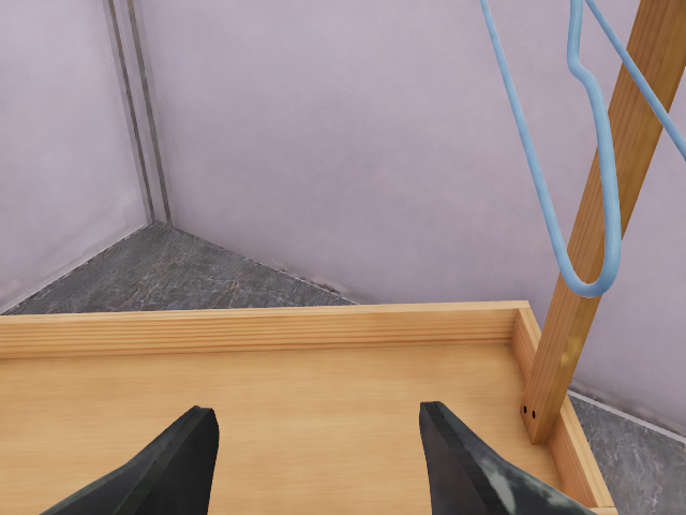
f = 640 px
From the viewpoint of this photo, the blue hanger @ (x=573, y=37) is 196 mm away.
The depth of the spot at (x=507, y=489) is 91 mm.
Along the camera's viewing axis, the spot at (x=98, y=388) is 592 mm out.
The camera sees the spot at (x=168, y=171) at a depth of 850 mm.
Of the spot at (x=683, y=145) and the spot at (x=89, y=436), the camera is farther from the spot at (x=89, y=436).
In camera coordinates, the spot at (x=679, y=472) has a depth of 533 mm.
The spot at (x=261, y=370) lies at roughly 610 mm from the camera.
